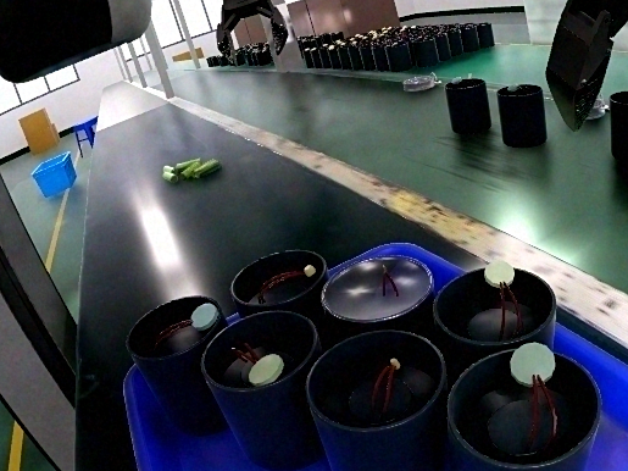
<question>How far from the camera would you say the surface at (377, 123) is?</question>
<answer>83.0 centimeters</answer>
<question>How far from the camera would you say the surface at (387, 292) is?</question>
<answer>25.9 centimeters</answer>
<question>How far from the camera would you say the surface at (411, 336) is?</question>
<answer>22.2 centimeters</answer>
